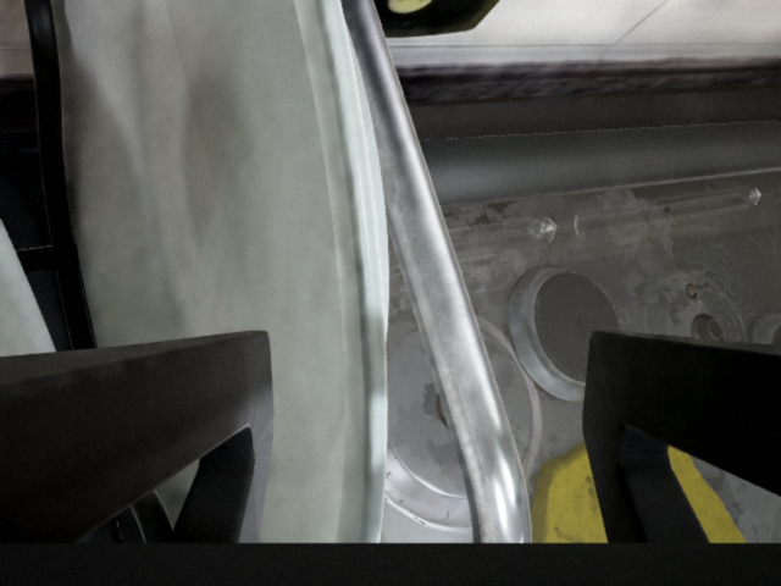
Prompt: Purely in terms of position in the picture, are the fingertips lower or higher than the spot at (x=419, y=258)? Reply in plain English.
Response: The fingertips are lower in the picture.

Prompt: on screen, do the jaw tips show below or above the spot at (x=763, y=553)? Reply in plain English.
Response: In the photo, the jaw tips are above the spot at (x=763, y=553).

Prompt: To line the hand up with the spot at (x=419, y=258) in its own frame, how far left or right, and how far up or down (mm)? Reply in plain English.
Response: To center the spot at (x=419, y=258) on the tool axis, the gripper moves 3mm to the right and 19mm down.

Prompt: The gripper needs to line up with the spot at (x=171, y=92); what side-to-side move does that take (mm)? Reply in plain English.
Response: My estimate is 69mm to the left.

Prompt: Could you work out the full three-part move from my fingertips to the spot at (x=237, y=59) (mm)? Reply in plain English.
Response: Should be 40mm to the left, 33mm up and 94mm forward.

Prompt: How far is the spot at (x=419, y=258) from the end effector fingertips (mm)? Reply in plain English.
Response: My estimate: 107mm.

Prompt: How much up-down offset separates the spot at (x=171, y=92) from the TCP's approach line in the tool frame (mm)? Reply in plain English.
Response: Jog 20mm up.

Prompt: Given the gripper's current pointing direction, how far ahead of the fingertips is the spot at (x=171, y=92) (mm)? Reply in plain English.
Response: 144mm ahead.

